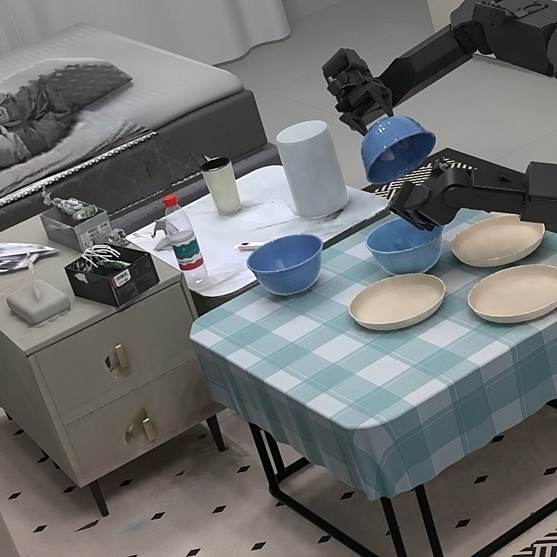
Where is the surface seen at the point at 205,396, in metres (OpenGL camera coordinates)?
(-0.171, -0.277, -3.382)

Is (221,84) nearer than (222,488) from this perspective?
No

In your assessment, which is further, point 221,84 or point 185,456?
point 221,84

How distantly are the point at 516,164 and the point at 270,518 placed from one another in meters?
1.782

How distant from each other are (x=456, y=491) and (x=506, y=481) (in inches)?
4.26

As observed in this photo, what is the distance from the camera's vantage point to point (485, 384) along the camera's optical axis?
2.672 meters

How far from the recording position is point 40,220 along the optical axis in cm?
382.2

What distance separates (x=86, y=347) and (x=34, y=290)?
22.0cm

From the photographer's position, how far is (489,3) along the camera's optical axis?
3100 mm

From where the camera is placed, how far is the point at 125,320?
127.02 inches

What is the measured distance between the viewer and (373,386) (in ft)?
8.812

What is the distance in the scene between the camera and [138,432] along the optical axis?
331.8cm

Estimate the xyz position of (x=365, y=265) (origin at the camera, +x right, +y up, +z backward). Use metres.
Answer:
(0.190, 0.028, -3.149)

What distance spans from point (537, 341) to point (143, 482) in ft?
3.823

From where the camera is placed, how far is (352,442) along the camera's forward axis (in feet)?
8.528

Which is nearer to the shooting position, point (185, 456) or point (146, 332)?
point (146, 332)

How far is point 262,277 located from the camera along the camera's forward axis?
3068 millimetres
